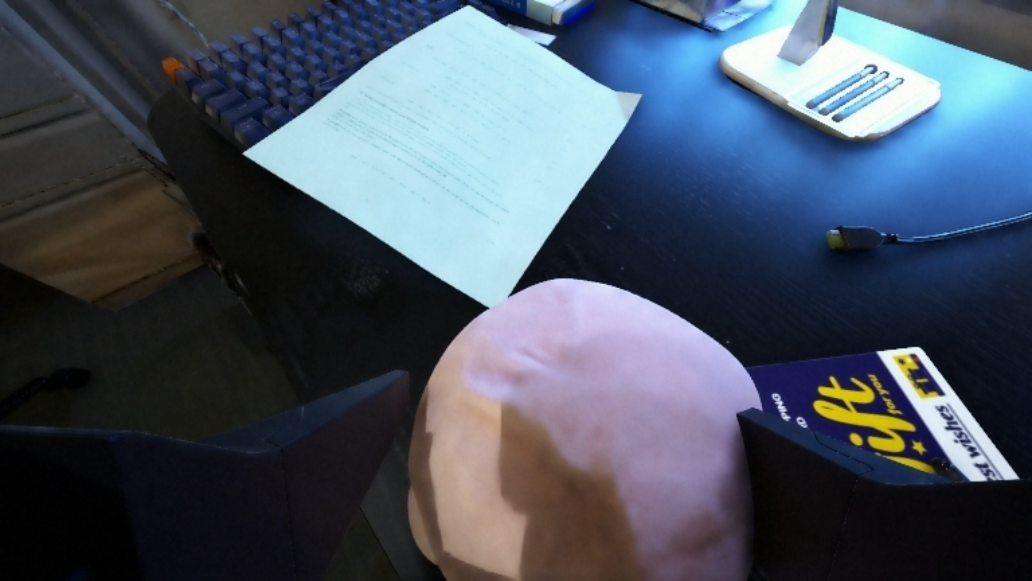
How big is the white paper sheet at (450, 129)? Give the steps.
Physical span ≈ 22.5 cm
Opposite edges: (357, 71), (569, 205)
Span in pixels = √((569 − 357)² + (205 − 71)²) = 251 px
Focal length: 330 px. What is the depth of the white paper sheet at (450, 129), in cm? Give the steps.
Depth = focal length × physical span / span in pixels = 330 × 22.5 / 251 = 29.6 cm
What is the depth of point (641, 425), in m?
0.075
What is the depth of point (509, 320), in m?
0.105
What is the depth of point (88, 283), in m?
0.903
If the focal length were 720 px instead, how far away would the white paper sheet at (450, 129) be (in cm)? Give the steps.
Depth = focal length × physical span / span in pixels = 720 × 22.5 / 251 = 64.5 cm
